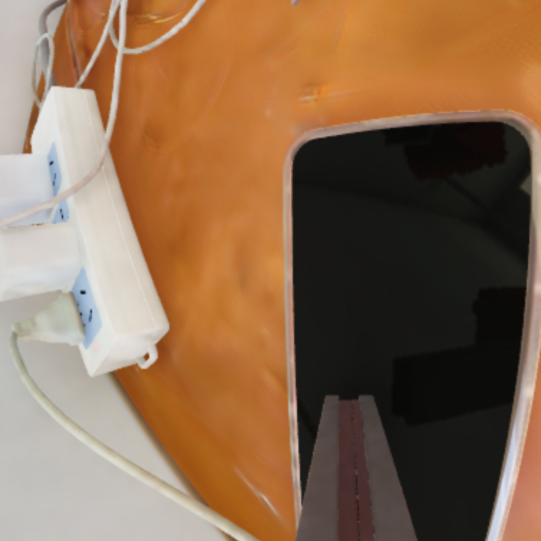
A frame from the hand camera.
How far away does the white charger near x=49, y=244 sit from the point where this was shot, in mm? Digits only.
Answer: 185
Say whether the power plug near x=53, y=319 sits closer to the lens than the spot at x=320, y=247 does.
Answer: no
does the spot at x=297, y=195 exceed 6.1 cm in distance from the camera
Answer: yes
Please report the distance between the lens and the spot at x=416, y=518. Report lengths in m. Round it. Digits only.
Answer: 0.10
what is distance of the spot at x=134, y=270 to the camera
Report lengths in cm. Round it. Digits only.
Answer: 20
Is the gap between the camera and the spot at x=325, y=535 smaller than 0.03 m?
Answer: no
